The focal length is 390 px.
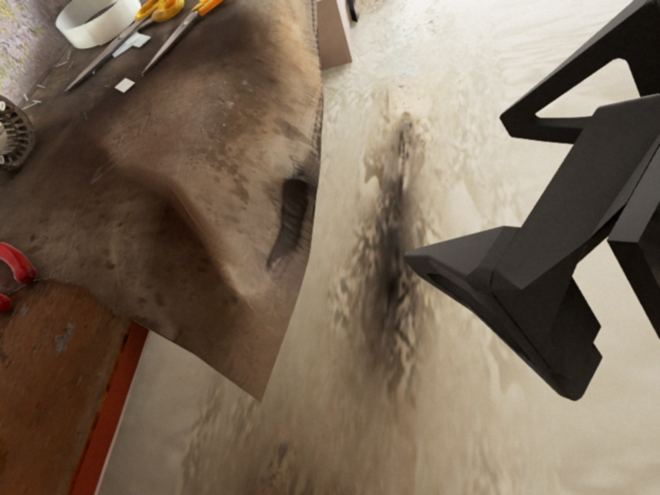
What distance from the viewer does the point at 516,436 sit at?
628 millimetres

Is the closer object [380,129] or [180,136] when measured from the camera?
[180,136]

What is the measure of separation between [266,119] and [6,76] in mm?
477

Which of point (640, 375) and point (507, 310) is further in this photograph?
point (640, 375)

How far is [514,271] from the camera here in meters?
0.097

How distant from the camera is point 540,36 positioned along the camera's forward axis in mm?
1048

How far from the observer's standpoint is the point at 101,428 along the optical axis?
0.336 meters

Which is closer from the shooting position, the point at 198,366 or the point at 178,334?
the point at 178,334

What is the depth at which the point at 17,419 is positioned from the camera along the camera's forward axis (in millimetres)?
345

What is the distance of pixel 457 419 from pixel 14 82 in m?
0.947

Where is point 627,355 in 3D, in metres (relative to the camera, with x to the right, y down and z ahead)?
(0.490, 0.178, 0.640)

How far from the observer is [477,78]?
1038 mm

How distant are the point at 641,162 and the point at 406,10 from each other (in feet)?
4.635

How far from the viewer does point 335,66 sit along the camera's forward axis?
4.052 feet

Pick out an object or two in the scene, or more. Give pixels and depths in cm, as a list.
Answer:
- red pliers (6, 250): 43.6 cm
- yellow scissors (168, 11): 64.1 cm
- toothed metallic ring (9, 161): 53.7 cm

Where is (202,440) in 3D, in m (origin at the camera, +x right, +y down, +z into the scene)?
(-0.253, 0.382, 0.770)

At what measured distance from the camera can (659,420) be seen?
1.929 ft

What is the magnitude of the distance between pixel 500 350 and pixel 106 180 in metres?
0.677
